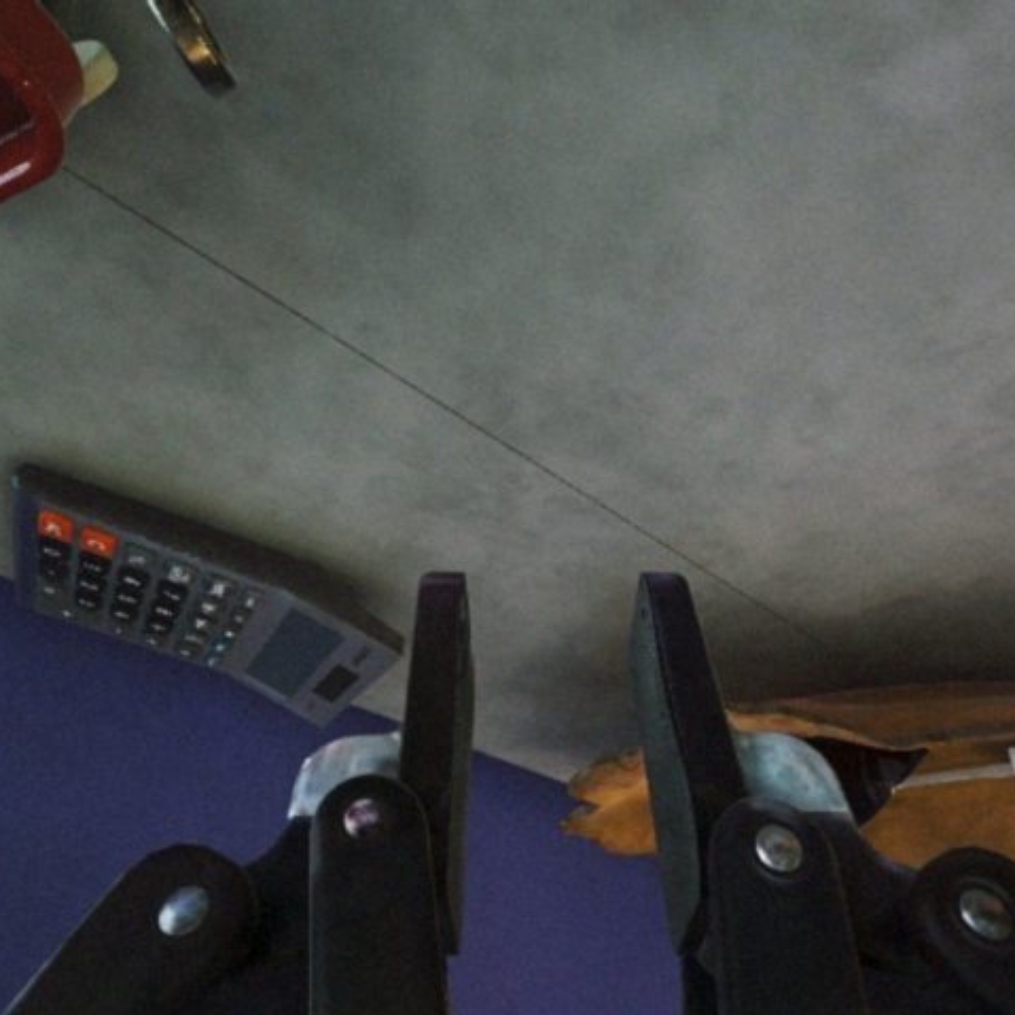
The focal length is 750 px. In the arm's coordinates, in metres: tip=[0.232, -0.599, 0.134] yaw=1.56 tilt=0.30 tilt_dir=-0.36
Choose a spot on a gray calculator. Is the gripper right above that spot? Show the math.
Gray calculator: at (246, 604)
Going straight down, the gripper lands at: (574, 283)
Offset right in the image: about -0.109 m
Offset up in the image: about -0.137 m
Image right, in the arm's axes = (cos(yaw), sin(yaw)) = (cos(1.56), sin(1.56)) = (0.011, 1.000)
Image up, in the arm's axes = (-sin(yaw), cos(yaw)) = (-1.000, 0.011)
Move = offset right * image right + offset up * image up = -0.109 * (0.011, 1.000) + (-0.137) * (-1.000, 0.011) = (0.136, -0.111) m
Target = tip + move = (0.232, -0.599) + (0.136, -0.111) = (0.368, -0.710) m
Length of the move = sqrt(0.136^2 + (-0.111)^2) = 0.176 m
Lined up (within 0.02 m)? 0.176 >= 0.02, so no
